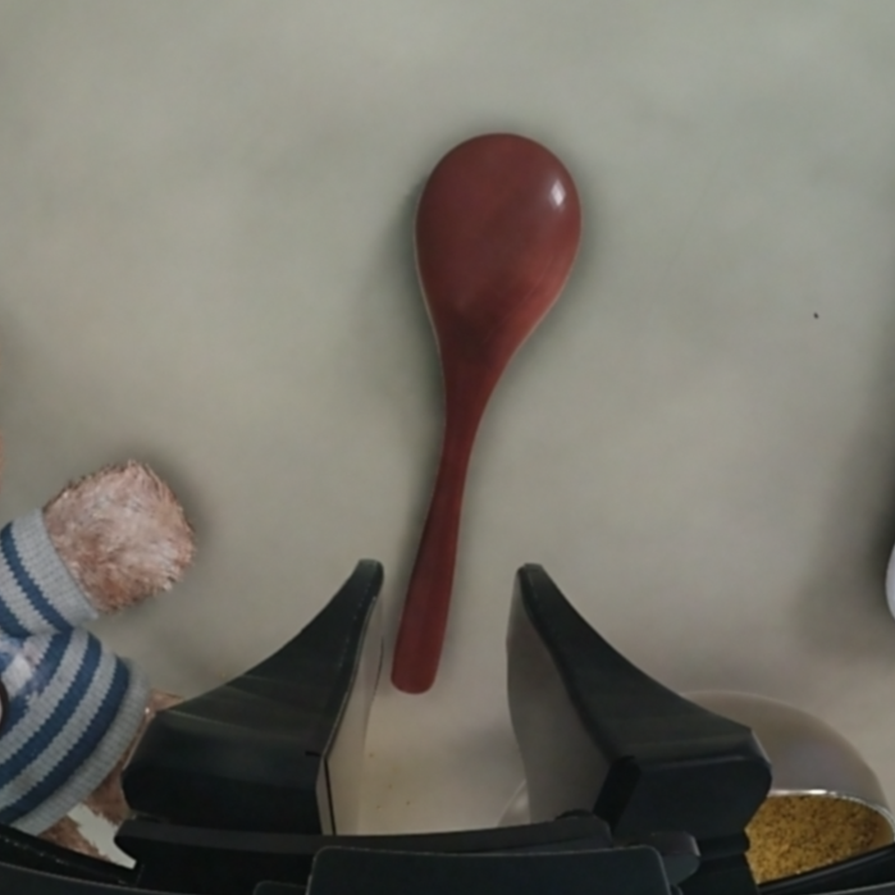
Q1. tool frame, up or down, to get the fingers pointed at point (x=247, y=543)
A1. In the gripper's frame, pointing straight at point (x=247, y=543) requires the gripper to move down.

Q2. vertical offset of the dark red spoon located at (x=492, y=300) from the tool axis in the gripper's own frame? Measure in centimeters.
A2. In end-effector coordinates, the vertical delta from the gripper's pointing axis to the dark red spoon is 5.9 cm up.

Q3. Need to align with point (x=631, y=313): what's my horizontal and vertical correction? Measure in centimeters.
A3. To face point (x=631, y=313) head-on, the hand should translate 4.8 cm to the right and 5.6 cm up.

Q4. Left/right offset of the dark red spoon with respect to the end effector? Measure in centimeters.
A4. The side offset from the fingertips to the dark red spoon works out to 1.0 cm to the right.

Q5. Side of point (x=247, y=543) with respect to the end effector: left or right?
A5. Aligning the TCP with point (x=247, y=543) requires a shift to the left.

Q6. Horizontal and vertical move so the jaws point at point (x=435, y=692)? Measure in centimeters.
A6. For the TCP to aim directly at point (x=435, y=692), the required in-plane correction is 0.4 cm to the left and 8.5 cm down.

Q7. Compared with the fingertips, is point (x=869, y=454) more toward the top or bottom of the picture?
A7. Point (x=869, y=454) is closer to the top edge than the fingertips.

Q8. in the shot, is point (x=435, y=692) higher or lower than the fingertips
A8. Point (x=435, y=692) is lower in the shot.

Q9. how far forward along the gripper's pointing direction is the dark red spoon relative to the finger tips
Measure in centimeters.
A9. The remaining forward travel before the fingers are even with the dark red spoon is 3.3 cm.

